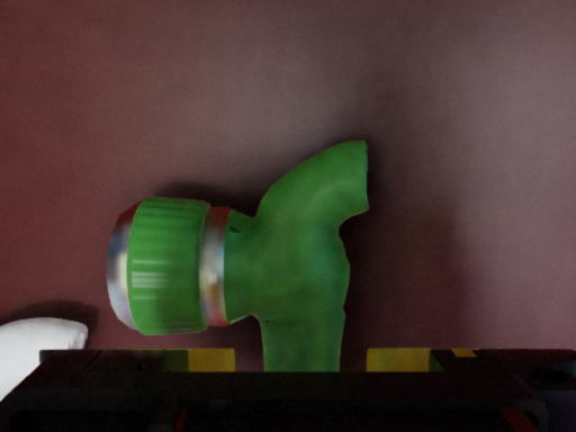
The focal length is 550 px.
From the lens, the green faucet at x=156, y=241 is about 15 cm away.
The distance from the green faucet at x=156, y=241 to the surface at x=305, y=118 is 6 cm.
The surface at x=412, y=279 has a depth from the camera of 18 cm.
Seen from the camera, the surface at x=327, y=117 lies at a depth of 18 cm.
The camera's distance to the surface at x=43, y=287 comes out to 21 cm.
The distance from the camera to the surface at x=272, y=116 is 18 cm.
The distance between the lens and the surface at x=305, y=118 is 18 cm.
